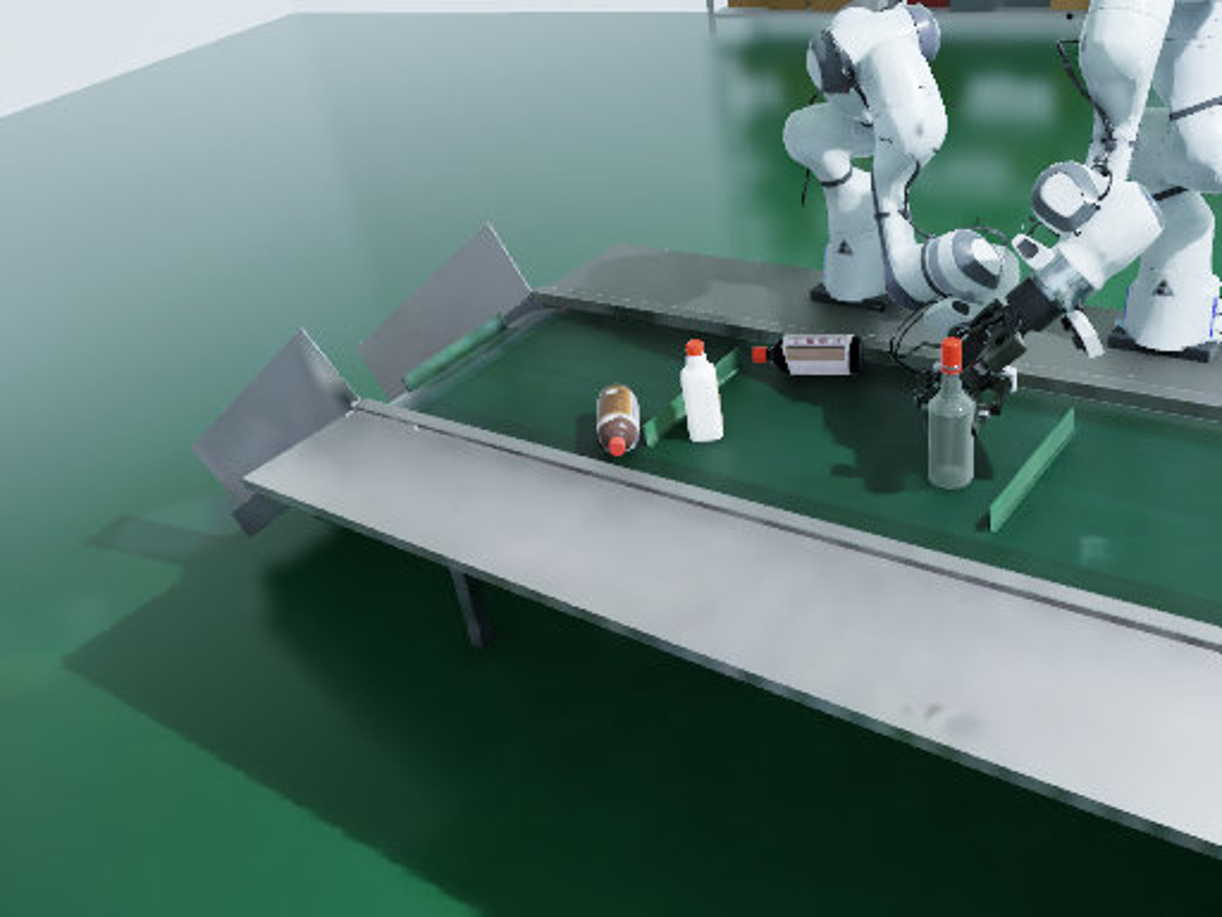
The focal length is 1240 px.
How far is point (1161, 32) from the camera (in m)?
1.738
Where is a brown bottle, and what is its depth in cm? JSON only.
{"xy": [612, 416], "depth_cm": 218.0}
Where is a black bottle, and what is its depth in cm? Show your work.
Location: (822, 347)
Edge pixels: (766, 354), (863, 354)
Apparent size = 863 - 766 = 97 px
Physical size ≈ 18.1 cm
Depth = focal length * physical size / apparent size = 1240 * 18.1 / 97 = 231.4 cm
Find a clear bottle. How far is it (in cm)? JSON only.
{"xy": [948, 404], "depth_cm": 187.5}
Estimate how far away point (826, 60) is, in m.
2.031
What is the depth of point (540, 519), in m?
2.050
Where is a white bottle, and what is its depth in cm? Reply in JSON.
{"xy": [705, 411], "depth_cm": 216.9}
